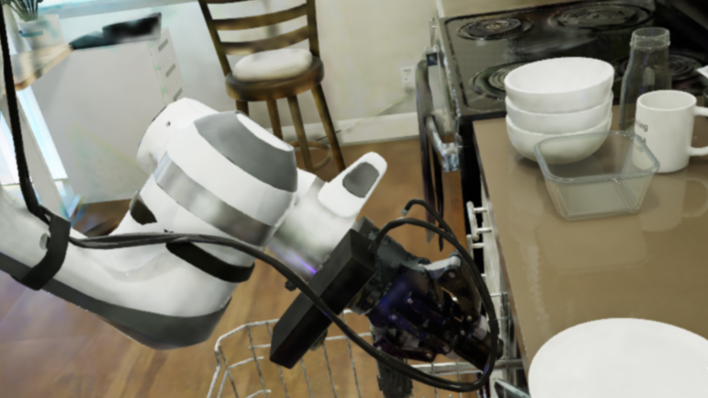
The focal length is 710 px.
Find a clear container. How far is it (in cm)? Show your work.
Position in the image: (623, 176)
Opposite edges: (545, 180), (659, 168)
Span in the image = sqrt((659 - 545)^2 + (180 - 168)^2) = 115 px
True span: about 14.6 cm
Depth = focal length * true span / span in the image = 710 * 14.6 / 115 = 90.1 cm
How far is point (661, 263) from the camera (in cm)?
87.4
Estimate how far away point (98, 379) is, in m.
2.31
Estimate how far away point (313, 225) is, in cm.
58.3
